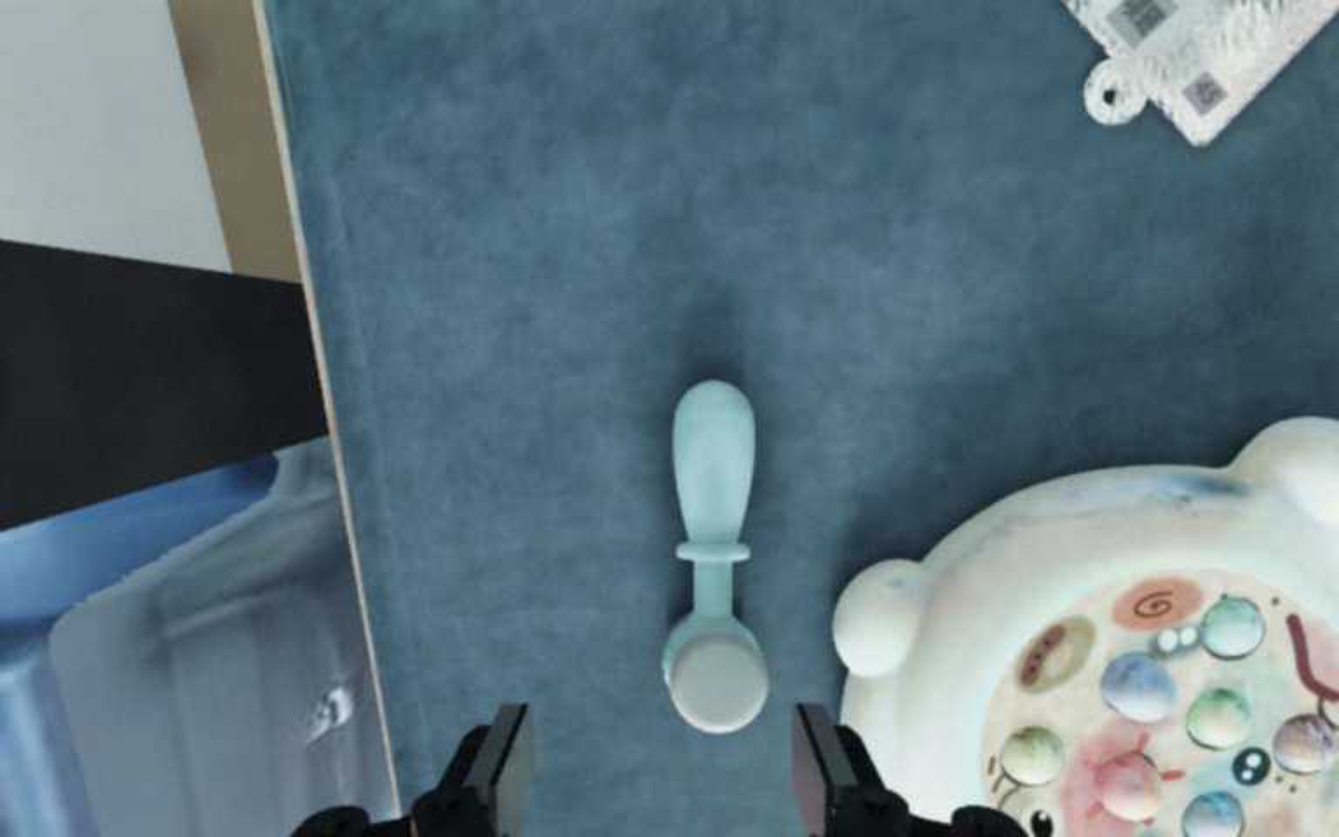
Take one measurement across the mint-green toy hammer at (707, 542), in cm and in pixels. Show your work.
Physical size ~ 12.5 cm
Edge pixels: (699, 383), (718, 732)
Size in pixels = sqrt((718 - 699)**2 + (732 - 383)**2) = 350 px
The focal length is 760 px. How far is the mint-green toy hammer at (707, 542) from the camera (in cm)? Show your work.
Depth = focal length * physical size / size in pixels = 760 * 12.5 / 350 = 27.1 cm
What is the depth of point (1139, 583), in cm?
27.8
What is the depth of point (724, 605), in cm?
28.9
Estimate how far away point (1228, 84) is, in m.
0.304
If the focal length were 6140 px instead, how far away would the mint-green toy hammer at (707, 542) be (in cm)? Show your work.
Depth = focal length * physical size / size in pixels = 6140 * 12.5 / 350 = 219.3 cm
